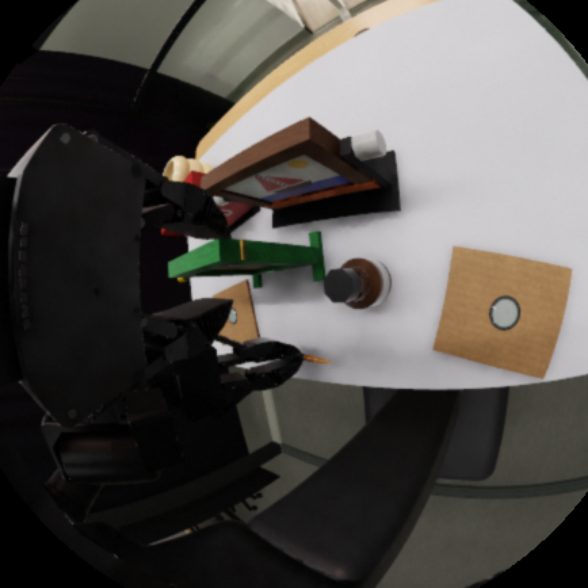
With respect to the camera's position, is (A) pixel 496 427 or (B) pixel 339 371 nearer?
(B) pixel 339 371

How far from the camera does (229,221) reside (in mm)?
415

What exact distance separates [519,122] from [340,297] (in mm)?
261

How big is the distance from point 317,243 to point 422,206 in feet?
0.44

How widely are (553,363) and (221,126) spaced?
0.75m

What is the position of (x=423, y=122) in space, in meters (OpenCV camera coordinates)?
(0.140, -0.184, 0.194)

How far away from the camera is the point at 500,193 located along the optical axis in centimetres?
15.7

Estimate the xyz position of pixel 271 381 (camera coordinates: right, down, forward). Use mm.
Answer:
(-27, 103, 278)

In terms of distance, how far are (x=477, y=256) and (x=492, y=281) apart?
0.03m

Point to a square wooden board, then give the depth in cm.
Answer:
(492, 291), 17.1 cm

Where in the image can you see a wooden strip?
[312,197]

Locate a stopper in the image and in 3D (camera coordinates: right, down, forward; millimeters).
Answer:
(339, 291), at (40, -2, 213)

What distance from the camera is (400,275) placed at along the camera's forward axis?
0.784 ft

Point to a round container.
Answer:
(373,278)

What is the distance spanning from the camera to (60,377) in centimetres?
4.1

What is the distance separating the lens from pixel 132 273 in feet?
0.23

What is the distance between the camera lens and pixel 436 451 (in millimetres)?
311

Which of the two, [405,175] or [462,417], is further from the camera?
[462,417]

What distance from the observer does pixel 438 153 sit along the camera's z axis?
0.19 m

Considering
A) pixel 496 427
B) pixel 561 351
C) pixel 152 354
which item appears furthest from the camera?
pixel 496 427

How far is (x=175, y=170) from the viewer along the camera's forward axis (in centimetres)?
40.1
